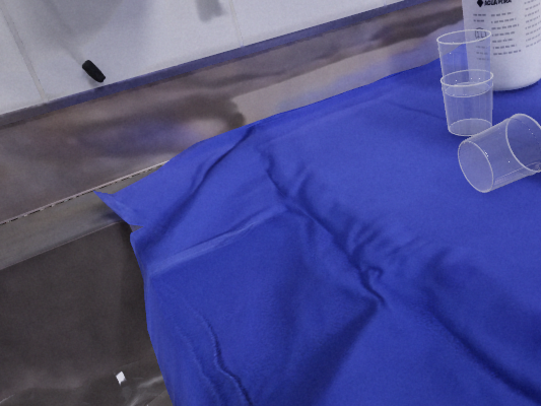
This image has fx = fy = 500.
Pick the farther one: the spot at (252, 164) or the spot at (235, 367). spot at (252, 164)
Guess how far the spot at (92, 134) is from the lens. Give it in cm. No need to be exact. 55
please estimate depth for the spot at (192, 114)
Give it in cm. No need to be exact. 58
